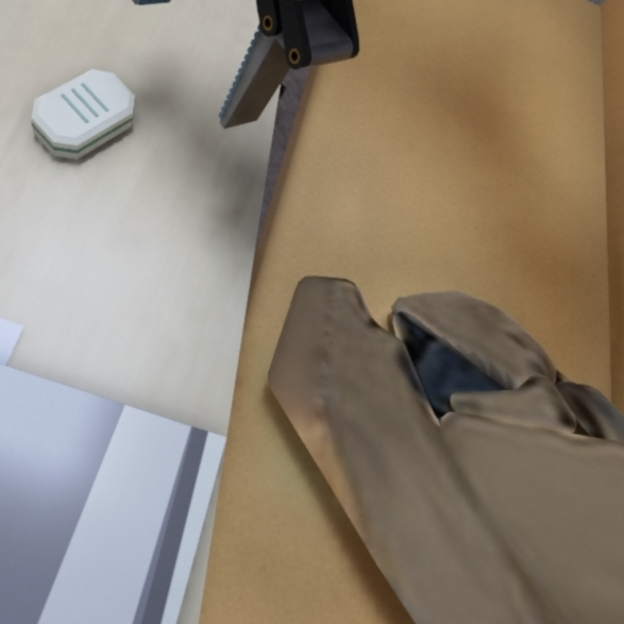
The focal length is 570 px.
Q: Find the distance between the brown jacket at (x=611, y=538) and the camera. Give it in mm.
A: Approximately 625 mm.
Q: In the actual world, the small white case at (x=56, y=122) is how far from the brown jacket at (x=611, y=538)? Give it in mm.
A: Just about 633 mm.
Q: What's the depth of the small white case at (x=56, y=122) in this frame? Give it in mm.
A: 335 mm from the camera.
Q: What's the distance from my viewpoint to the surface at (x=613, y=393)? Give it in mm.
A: Approximately 856 mm.
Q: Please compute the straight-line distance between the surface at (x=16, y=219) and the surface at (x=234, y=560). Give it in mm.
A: Estimated: 428 mm.
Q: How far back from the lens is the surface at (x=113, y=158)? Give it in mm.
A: Approximately 366 mm.
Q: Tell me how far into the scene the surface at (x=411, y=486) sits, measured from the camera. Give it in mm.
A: Roughly 590 mm from the viewpoint.
